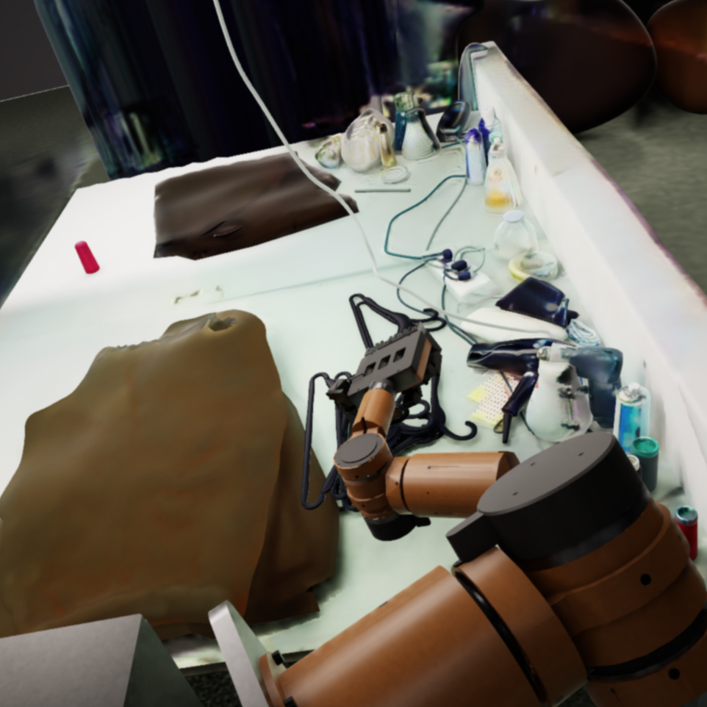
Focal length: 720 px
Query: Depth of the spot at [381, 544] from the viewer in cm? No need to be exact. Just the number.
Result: 123
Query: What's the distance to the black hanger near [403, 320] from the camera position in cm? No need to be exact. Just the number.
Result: 173
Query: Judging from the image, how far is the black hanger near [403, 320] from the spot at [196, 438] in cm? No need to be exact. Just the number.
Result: 61
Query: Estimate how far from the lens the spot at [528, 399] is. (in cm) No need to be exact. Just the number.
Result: 141
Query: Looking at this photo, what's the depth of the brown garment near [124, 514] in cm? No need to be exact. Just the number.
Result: 129
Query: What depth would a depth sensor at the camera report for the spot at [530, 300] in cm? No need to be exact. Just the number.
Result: 165
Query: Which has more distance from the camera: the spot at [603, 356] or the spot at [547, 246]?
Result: spot at [547, 246]
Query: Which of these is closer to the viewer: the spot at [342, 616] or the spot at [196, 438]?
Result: spot at [342, 616]
